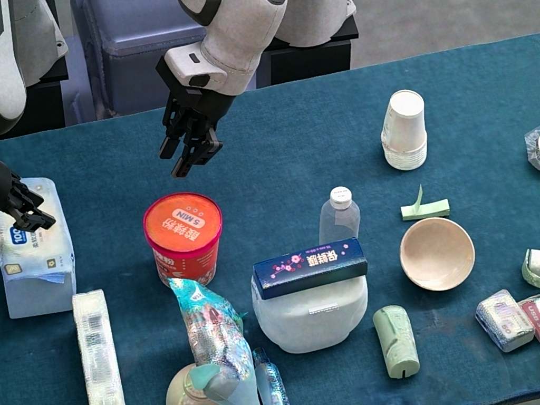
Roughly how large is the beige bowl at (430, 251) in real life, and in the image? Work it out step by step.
Physical size ≈ 11.7 cm
Edge pixels: (399, 253), (474, 253)
Apparent size = 474 - 399 = 75 px
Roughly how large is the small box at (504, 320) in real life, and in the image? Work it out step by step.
Physical size ≈ 8.9 cm
Edge pixels: (487, 298), (522, 344)
Apparent size = √((522 - 487)² + (344 - 298)²) = 58 px
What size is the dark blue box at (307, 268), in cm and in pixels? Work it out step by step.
Physical size ≈ 16.4 cm
Edge pixels: (254, 282), (363, 254)
Apparent size = √((363 - 254)² + (282 - 254)²) = 113 px
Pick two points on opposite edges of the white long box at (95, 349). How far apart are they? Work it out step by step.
Physical size ≈ 5.0 cm
Edge pixels: (80, 352), (114, 346)
Apparent size = √((114 - 80)² + (352 - 346)²) = 35 px
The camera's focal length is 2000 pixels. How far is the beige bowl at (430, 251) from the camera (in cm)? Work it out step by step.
Distance from the camera = focal length · physical size / apparent size = 2000 · 11.7 / 75 = 312.0 cm
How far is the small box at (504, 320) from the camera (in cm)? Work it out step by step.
Distance from the camera = focal length · physical size / apparent size = 2000 · 8.9 / 58 = 306.9 cm
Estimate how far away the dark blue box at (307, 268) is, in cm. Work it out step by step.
Distance from the camera = focal length · physical size / apparent size = 2000 · 16.4 / 113 = 290.3 cm
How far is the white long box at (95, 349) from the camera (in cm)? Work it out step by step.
Distance from the camera = focal length · physical size / apparent size = 2000 · 5.0 / 35 = 285.7 cm
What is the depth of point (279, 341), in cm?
296.9
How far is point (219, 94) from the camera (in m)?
2.928
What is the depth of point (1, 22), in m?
2.713
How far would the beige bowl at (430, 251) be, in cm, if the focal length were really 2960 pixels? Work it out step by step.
Distance from the camera = focal length · physical size / apparent size = 2960 · 11.7 / 75 = 461.8 cm
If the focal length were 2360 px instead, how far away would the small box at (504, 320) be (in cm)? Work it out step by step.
Distance from the camera = focal length · physical size / apparent size = 2360 · 8.9 / 58 = 362.1 cm
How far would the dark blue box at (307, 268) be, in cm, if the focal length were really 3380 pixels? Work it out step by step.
Distance from the camera = focal length · physical size / apparent size = 3380 · 16.4 / 113 = 490.5 cm
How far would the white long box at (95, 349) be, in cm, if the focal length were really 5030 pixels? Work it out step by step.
Distance from the camera = focal length · physical size / apparent size = 5030 · 5.0 / 35 = 718.6 cm
